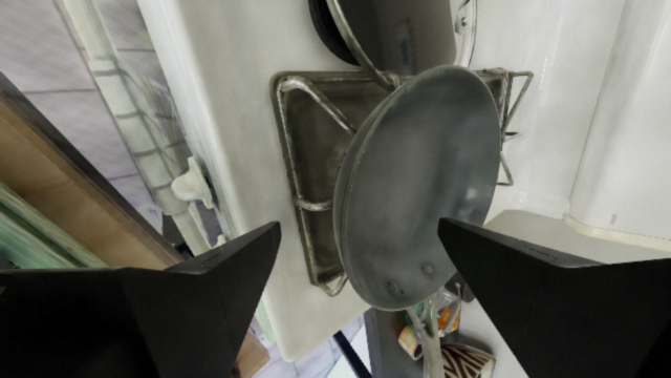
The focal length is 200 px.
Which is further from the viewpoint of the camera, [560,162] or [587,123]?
[560,162]

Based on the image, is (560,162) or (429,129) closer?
(429,129)

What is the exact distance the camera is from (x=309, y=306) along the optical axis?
232 millimetres

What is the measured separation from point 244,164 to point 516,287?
0.16 m

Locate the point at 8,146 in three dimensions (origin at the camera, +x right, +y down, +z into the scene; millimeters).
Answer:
(-270, -35, 165)

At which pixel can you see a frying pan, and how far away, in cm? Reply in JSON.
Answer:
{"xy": [418, 151], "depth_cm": 21.1}

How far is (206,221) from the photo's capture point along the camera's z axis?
96.1 centimetres

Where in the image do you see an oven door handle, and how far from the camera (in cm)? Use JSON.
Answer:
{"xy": [106, 49], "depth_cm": 19.2}

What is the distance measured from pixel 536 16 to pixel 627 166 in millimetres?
291

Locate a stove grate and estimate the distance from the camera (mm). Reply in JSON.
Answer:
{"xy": [498, 69], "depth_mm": 291}

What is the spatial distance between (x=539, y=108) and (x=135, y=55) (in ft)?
4.00

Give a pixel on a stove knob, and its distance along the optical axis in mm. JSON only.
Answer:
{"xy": [186, 190], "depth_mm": 181}

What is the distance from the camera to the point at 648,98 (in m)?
0.28

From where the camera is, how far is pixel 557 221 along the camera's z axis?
0.58 metres

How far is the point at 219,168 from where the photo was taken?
14.8cm

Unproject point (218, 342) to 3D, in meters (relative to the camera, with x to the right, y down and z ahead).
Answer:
(-0.035, 0.046, 0.060)

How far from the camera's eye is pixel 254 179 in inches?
6.29

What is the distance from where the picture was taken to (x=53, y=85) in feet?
2.12

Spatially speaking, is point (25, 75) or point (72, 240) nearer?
point (72, 240)

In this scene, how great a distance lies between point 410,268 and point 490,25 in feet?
1.21

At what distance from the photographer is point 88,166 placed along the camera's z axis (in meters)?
0.22
